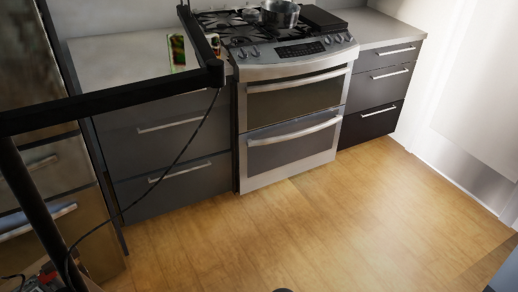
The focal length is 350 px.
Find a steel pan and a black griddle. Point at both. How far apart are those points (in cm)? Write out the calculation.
Steel pan: at (279, 11), depth ≈ 210.1 cm
Black griddle: at (319, 23), depth ≈ 198.9 cm
Difference in the image plane ≈ 25.7 cm
Depth difference = 210.1 − 198.9 = 11.2 cm
Straight-line distance = √(difference in the image plane² + depth difference²) = √(25.7² + 11.2²) = 28.0 cm
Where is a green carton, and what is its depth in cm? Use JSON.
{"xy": [177, 56], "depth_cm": 155.2}
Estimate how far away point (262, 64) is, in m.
1.714
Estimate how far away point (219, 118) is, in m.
1.869
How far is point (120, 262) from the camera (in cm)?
170.1
